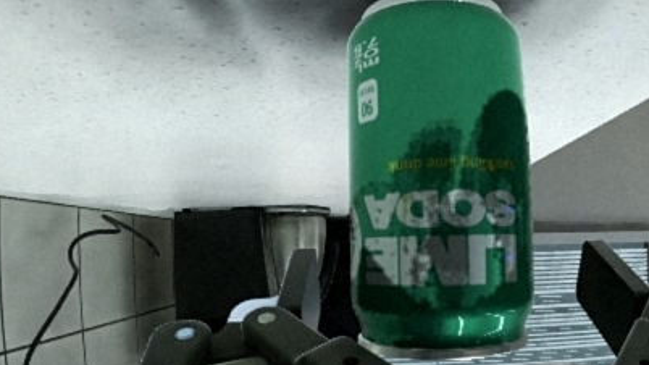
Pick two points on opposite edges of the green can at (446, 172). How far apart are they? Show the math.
Actual size ≈ 5.3 cm
Endpoints: (349, 175), (531, 171)
Size in the image = √((531 − 349)² + (175 − 171)²) = 182 px
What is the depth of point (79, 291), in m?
0.753
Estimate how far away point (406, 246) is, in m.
0.137
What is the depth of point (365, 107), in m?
0.146
